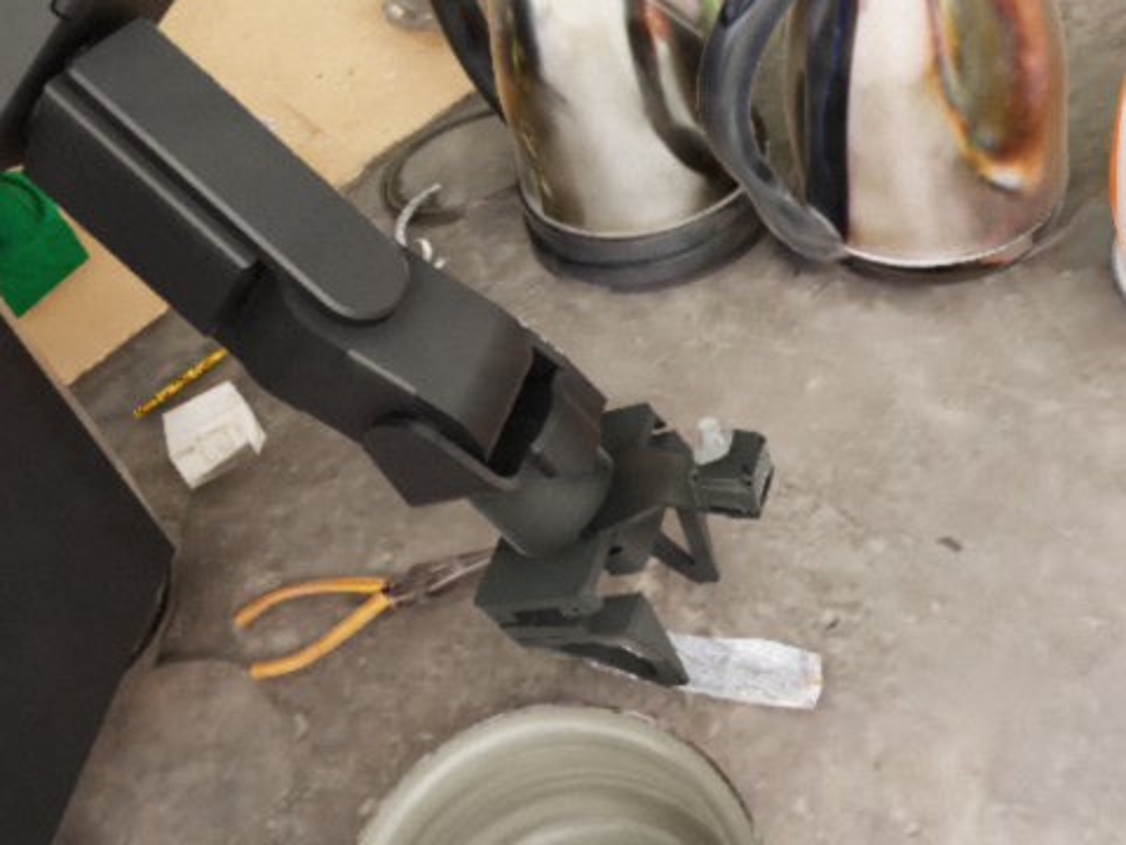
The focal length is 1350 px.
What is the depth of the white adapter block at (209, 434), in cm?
77.6
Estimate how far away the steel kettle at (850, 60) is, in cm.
71.4
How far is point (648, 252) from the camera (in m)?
0.812
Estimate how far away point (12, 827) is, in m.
0.589
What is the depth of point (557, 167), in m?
0.799
